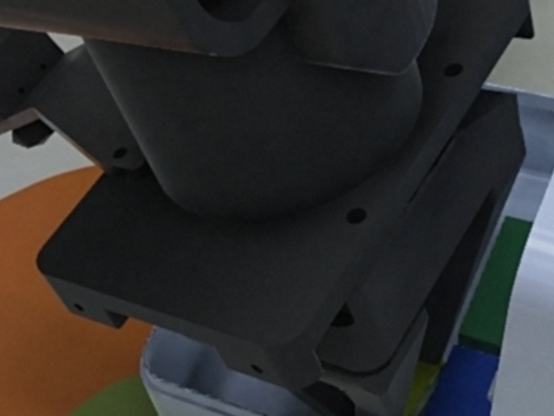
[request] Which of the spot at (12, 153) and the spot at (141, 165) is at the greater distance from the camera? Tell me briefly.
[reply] The spot at (12, 153) is farther.
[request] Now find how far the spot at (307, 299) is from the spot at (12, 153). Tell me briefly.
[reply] It's about 227mm.
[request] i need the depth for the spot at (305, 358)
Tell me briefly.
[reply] Somewhere near 181mm.
